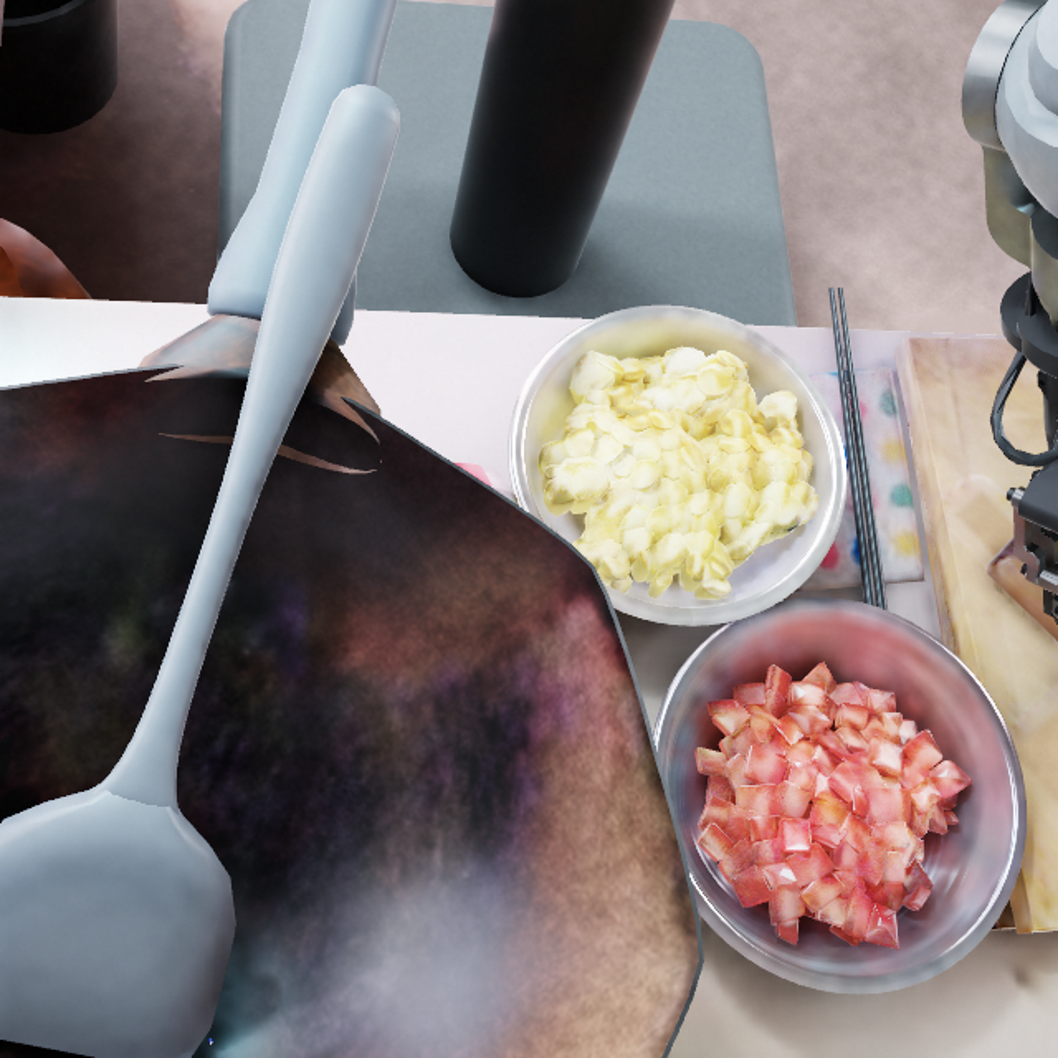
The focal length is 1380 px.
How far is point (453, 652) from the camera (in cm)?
49.3
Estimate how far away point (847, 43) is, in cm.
184.6
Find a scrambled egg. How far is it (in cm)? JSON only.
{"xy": [612, 382], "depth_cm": 71.6}
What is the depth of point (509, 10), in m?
1.007
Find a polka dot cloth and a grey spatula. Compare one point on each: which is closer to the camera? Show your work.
Polka dot cloth: pixel (883, 476), depth ≈ 76.4 cm
Grey spatula: pixel (76, 905), depth ≈ 44.0 cm
Depths: 44.0 < 76.4
Answer: grey spatula
